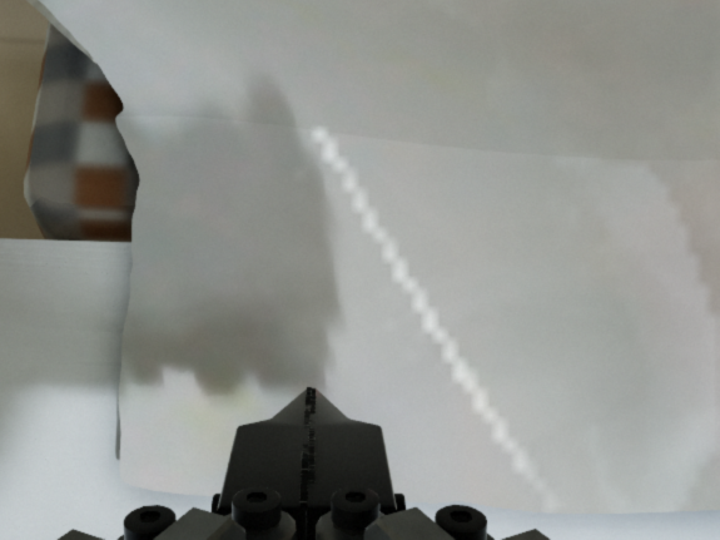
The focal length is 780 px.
Relative to the gripper, is pixel (x=202, y=239) on the left?
A) No
B) Yes
Answer: B
How far is pixel (x=163, y=193) laterally from where the fingertips are?
A) 41 mm to the left
B) 41 mm to the right
Answer: A
How far above or below the gripper's pointing line does pixel (x=202, y=239) sit in the in-hand camera?
A) 26 mm down
B) 26 mm up
Answer: B
